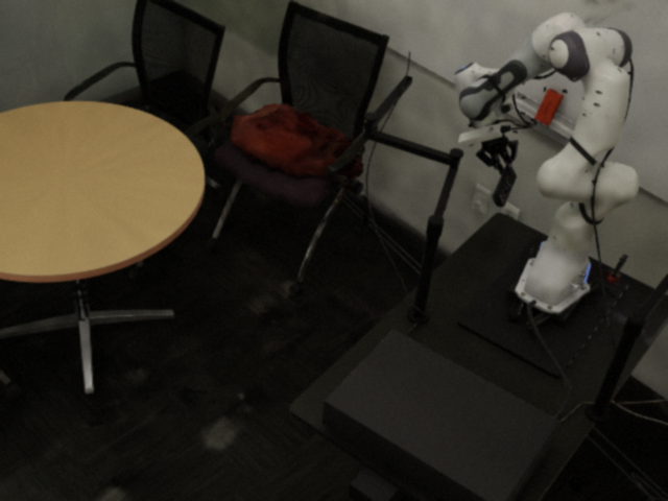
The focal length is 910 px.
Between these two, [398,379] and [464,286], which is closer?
[398,379]

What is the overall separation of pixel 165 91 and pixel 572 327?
2.00m

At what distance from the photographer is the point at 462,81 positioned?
8.606 ft

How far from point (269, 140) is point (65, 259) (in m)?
1.12

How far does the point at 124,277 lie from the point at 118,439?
2.638ft

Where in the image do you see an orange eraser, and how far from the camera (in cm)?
(551, 97), 301.0 cm

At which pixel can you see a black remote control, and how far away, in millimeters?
(498,193), 2665 millimeters

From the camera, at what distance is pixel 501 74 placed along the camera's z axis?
7.935 ft

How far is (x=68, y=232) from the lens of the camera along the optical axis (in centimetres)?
278.3

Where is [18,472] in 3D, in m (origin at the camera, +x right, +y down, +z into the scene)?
(-1.033, 0.726, 2.981)

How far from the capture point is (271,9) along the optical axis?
3987 mm

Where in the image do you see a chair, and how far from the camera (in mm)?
[174, 43], 3521 mm

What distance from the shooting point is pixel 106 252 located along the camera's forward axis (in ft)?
8.96

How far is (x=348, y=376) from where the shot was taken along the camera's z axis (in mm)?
2188

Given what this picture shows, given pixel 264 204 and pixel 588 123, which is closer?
pixel 588 123

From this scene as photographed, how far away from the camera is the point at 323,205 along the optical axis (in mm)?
4126

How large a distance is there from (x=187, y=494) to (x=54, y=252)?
901 millimetres

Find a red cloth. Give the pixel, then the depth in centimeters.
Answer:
(279, 148), 351.8 centimeters

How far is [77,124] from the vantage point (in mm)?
3205

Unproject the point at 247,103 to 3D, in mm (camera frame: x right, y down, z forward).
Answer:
(-420, -715, 4441)

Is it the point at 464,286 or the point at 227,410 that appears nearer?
the point at 464,286
